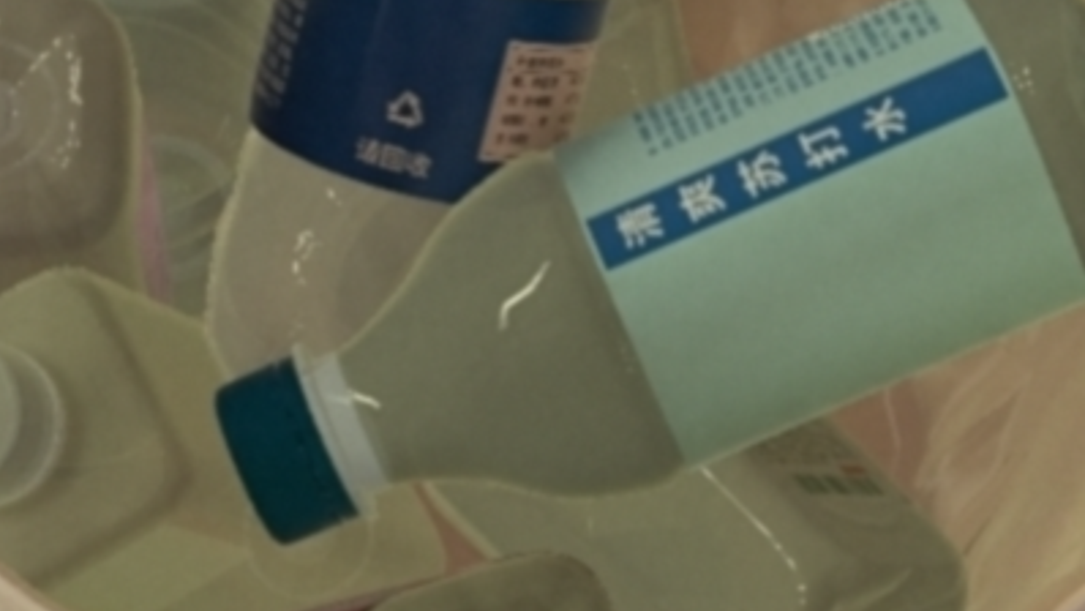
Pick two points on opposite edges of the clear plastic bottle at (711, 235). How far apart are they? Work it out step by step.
Physical size ≈ 6.0 cm
Opposite edges: (654, 104), (795, 425)
Apparent size = √((795 - 654)² + (425 - 104)²) = 351 px
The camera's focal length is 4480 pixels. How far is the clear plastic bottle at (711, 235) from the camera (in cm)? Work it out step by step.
Distance = focal length · physical size / apparent size = 4480 · 6.0 / 351 = 76.6 cm
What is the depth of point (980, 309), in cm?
75.4
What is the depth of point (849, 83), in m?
0.752
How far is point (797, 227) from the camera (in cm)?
74.3
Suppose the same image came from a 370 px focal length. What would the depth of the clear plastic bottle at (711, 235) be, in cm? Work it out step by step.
Distance = focal length · physical size / apparent size = 370 · 6.0 / 351 = 6.3 cm
